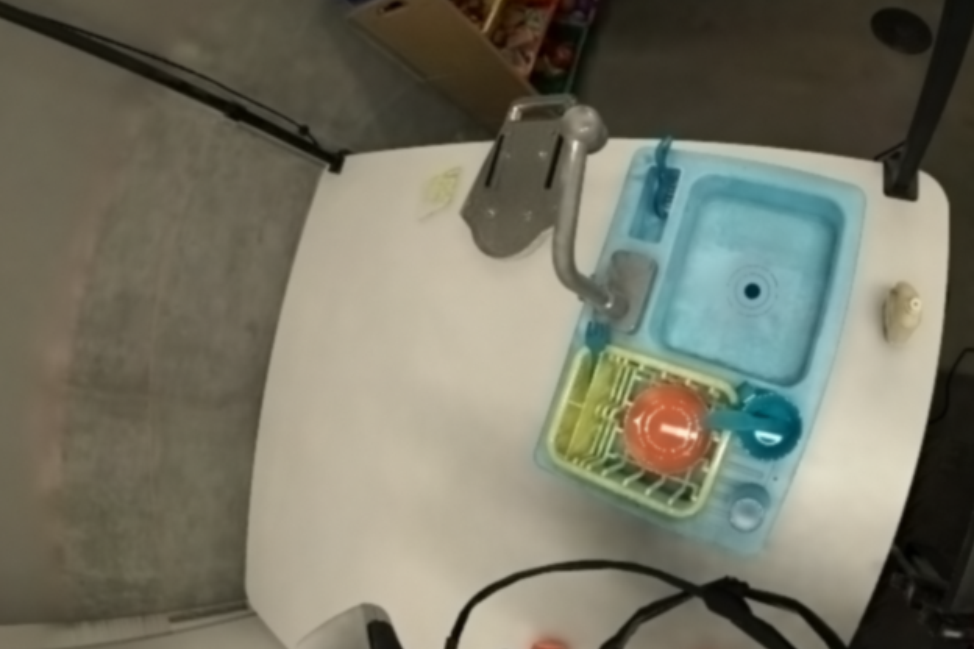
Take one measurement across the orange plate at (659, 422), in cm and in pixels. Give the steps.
Real span ≈ 9.7 cm
Edge pixels: (636, 460), (699, 397)
Apparent span = √((699 − 636)² + (460 − 397)²) = 89 px
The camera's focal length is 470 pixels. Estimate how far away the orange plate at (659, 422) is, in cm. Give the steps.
Depth = focal length × real span / apparent span = 470 × 9.7 / 89 = 51.2 cm
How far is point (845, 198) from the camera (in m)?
0.39
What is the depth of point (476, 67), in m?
1.07
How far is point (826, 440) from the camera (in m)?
0.45
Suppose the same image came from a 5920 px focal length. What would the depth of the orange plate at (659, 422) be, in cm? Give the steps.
Depth = focal length × real span / apparent span = 5920 × 9.7 / 89 = 645.2 cm
